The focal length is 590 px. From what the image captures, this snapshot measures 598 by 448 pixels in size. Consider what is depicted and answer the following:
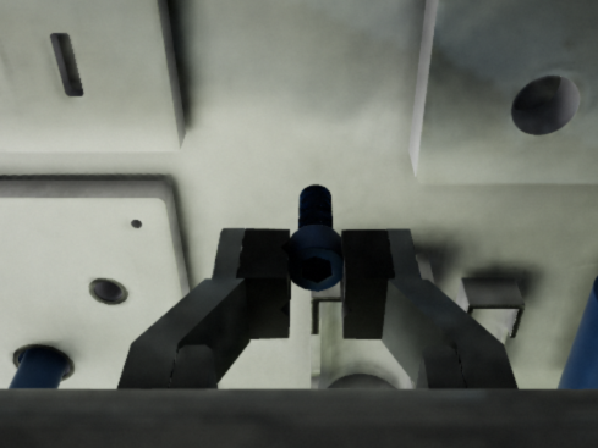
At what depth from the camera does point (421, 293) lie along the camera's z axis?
0.108 meters

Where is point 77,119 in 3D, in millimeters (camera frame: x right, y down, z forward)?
(-60, -28, 158)

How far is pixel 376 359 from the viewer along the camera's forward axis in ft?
0.759

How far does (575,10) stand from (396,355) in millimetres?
89

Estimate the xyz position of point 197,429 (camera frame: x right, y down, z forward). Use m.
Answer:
(-0.013, 0.026, 0.078)

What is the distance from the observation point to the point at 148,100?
0.155 metres

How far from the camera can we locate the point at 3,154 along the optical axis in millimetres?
176

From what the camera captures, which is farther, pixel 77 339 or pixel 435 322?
pixel 77 339

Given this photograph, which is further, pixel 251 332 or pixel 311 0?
pixel 311 0

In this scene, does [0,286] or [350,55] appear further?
[0,286]

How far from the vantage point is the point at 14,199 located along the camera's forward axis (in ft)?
0.577

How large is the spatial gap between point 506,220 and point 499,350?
101 millimetres

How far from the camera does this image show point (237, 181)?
18.1 centimetres

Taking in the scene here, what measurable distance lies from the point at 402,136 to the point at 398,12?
3.7 cm

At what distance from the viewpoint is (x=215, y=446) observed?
0.249 feet

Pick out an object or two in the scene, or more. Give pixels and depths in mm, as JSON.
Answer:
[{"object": "small blue fastener", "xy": [310, 244], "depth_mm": 122}]

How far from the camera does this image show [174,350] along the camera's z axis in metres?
0.098

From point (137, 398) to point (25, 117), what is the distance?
0.106 metres
